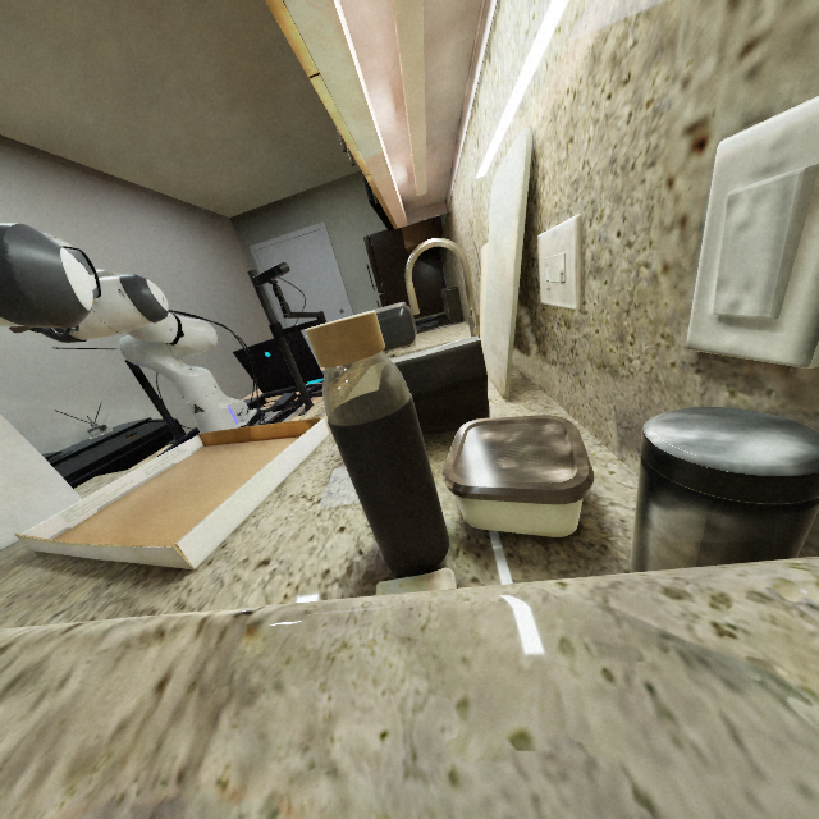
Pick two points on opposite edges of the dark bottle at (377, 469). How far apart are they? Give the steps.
Physical size ≈ 6.5 cm
Edge pixels: (350, 478), (427, 455)
Size in pixels = √((427 - 350)² + (478 - 455)²) = 80 px
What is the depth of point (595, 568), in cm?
21.7
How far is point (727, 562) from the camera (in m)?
0.14
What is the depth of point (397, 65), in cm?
52.6
